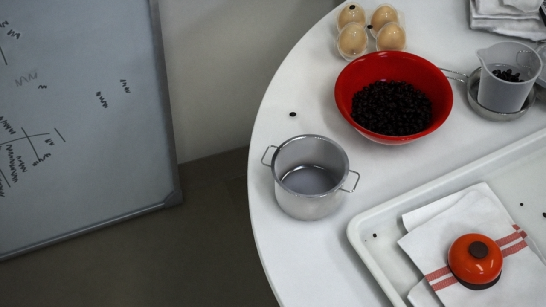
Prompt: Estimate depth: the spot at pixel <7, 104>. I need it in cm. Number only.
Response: 150.8

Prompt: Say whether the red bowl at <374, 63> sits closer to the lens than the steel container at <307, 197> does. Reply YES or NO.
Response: NO

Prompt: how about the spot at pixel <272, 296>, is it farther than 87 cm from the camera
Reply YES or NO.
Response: YES

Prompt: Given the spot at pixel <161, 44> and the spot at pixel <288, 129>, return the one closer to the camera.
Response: spot at pixel <288, 129>

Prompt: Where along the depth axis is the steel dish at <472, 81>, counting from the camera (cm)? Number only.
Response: 116.6

